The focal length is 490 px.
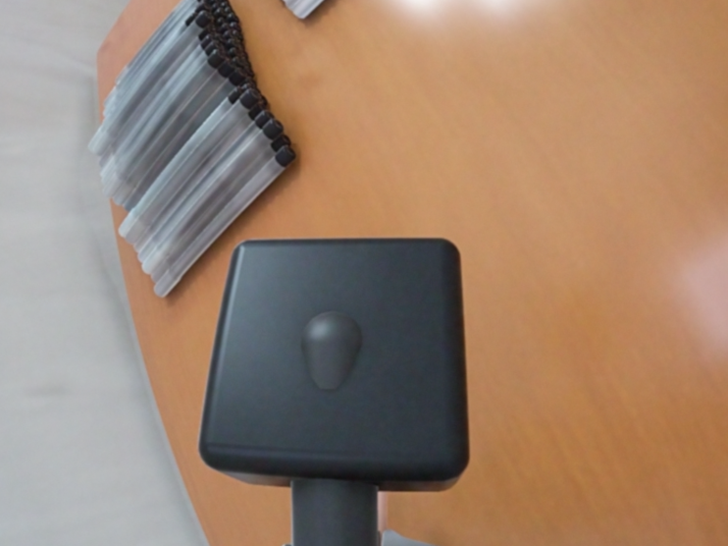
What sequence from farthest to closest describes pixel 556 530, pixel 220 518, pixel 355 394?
pixel 220 518 → pixel 556 530 → pixel 355 394

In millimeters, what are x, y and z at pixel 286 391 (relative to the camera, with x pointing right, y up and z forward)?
(-12, -17, 71)

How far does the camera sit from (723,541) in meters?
0.123

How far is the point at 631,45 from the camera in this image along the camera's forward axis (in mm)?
155

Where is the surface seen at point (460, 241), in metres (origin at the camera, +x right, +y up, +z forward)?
(0.039, 0.013, 0.195)

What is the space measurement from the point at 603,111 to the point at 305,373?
154 mm

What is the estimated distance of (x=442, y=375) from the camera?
0.229 ft

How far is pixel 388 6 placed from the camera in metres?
0.226

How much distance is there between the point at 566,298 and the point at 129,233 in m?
0.280

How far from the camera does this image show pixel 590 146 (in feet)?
0.542

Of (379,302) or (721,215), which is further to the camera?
(721,215)

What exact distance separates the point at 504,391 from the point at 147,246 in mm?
248

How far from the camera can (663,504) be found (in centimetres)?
13.9

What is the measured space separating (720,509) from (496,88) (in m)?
0.188

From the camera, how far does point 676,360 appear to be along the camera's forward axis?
0.467 feet

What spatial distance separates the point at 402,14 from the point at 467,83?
0.193 ft

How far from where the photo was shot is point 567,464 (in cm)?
16.3

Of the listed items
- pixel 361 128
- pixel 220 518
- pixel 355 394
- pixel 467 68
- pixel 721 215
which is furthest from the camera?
pixel 220 518

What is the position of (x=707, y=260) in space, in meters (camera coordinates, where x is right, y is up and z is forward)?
(0.117, 0.005, 0.138)

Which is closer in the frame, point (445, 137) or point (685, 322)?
point (685, 322)

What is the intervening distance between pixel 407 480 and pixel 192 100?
0.278 metres

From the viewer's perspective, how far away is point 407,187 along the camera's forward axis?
21.2cm
